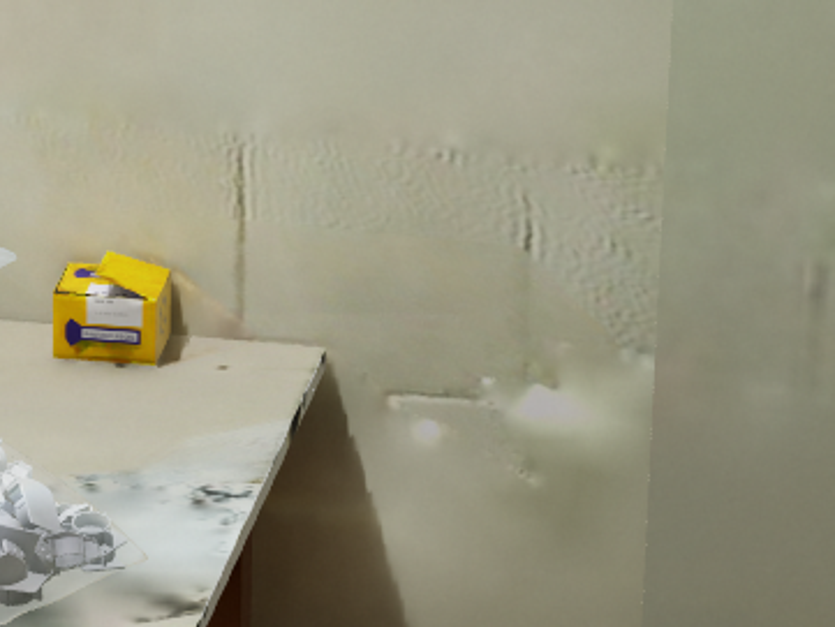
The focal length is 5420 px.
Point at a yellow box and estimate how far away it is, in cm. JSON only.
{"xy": [91, 311], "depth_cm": 382.9}
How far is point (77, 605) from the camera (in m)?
3.481
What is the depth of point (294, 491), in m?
3.922
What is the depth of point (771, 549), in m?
3.859
